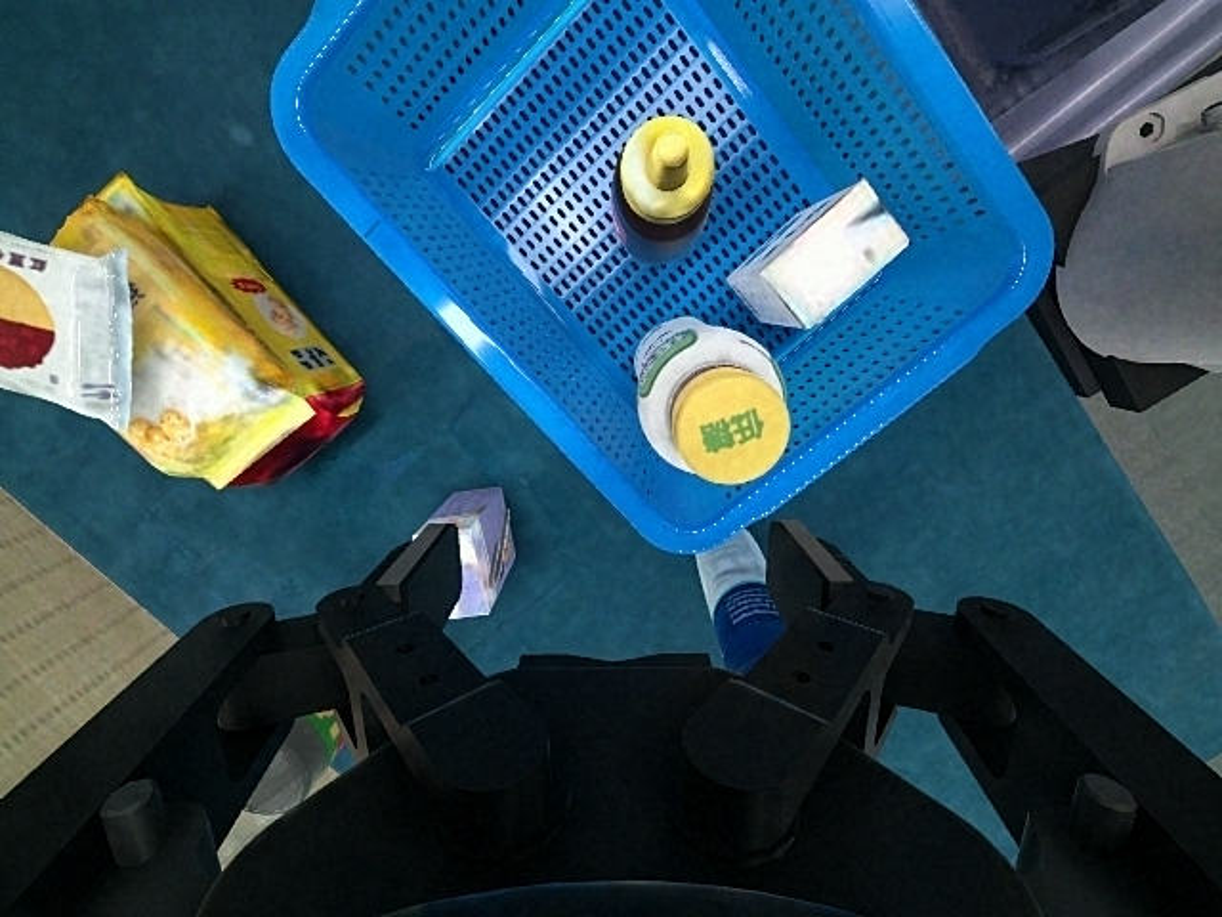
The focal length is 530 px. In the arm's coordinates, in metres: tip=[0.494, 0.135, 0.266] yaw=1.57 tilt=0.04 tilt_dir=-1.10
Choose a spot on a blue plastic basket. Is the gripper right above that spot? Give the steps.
Blue plastic basket: at (308, 125)
Where the gripper would land: (625, 396)
Error right in the picture ~ -0.160 m
Error up in the picture ~ 0.156 m
Picture right, in the arm's axes = (cos(yaw), sin(yaw)) = (cos(1.57), sin(1.57)) = (0.001, 1.000)
Picture up, in the arm's axes = (-sin(yaw), cos(yaw)) = (-1.000, 0.001)
Move = error right * picture right + error up * picture up = -0.160 * (0.001, 1.000) + 0.156 * (-1.000, 0.001) = (-0.156, -0.160) m
New position = tip + move = (0.494, 0.135) + (-0.156, -0.160) = (0.338, -0.025) m
Length of the move = sqrt((-0.156)**2 + (-0.160)**2) = 0.223 m
Lined up (within 0.02 m)? 0.223 >= 0.02, so no
